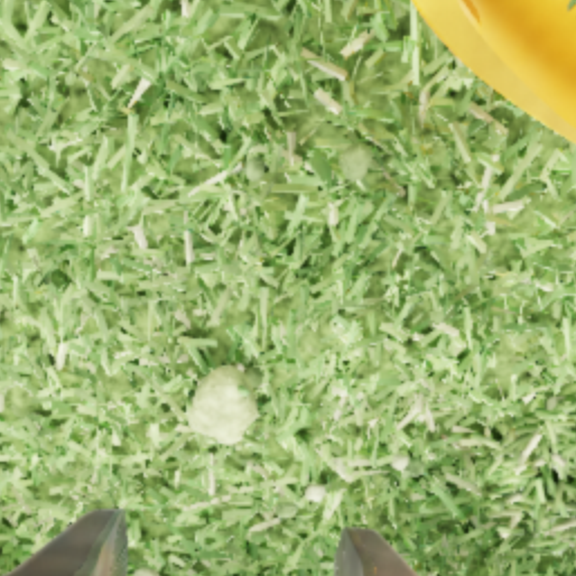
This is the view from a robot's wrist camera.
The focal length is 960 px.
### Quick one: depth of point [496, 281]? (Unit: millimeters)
~187 millimeters.

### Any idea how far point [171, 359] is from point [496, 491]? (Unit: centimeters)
~7.9 centimeters.

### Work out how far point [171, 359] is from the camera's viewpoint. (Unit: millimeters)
~194 millimeters.

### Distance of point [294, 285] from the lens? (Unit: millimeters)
~189 millimeters.

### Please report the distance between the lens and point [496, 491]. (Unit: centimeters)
~21.2 centimeters.

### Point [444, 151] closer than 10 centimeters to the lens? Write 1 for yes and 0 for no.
0

